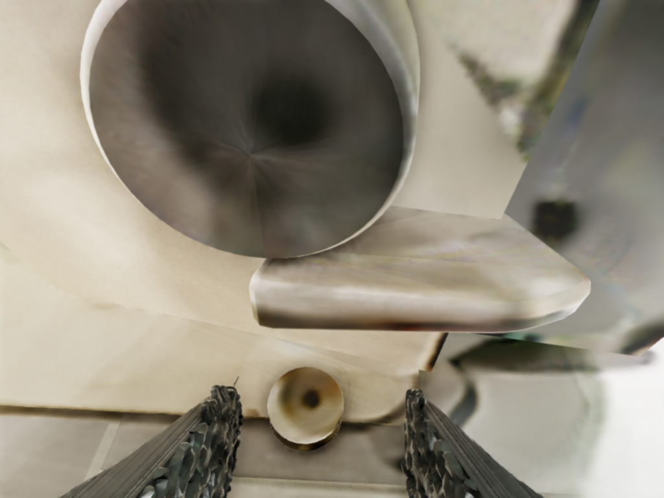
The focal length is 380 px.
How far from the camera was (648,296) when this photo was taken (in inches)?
4.16

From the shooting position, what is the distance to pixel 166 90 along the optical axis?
0.162 ft

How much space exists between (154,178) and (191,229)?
11 mm

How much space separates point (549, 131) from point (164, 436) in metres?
0.09

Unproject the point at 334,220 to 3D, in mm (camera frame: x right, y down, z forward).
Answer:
(0, -5, 64)

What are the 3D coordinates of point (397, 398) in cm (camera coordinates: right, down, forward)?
(2.2, 5.1, 13.0)

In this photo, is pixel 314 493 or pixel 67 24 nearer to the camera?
pixel 67 24

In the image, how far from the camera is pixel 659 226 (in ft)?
0.30

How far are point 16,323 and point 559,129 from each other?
0.612 feet

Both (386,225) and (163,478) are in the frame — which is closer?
(163,478)

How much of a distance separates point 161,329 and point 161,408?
0.105 ft

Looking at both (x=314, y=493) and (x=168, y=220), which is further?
(x=314, y=493)

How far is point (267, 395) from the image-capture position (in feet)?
0.42

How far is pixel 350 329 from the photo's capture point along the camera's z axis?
73 millimetres

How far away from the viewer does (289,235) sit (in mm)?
67

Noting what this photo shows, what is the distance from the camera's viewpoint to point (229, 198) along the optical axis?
0.06 m

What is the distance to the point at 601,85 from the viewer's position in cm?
7.1

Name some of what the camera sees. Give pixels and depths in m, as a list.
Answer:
- metal bobbin (305, 390): 0.121 m
